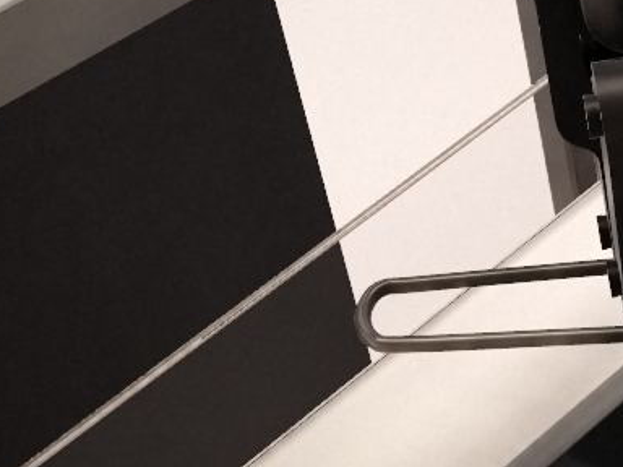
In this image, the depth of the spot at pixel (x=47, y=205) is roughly 56 cm.
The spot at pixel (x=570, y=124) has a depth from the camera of 27 cm.
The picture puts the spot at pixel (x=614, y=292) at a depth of 27 cm.
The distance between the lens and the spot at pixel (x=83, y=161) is 57 cm.
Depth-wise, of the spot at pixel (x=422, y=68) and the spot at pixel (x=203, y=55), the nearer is the spot at pixel (x=203, y=55).
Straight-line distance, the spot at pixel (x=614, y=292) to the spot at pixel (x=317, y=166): 36 cm.
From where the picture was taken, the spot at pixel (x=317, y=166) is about 63 cm away.
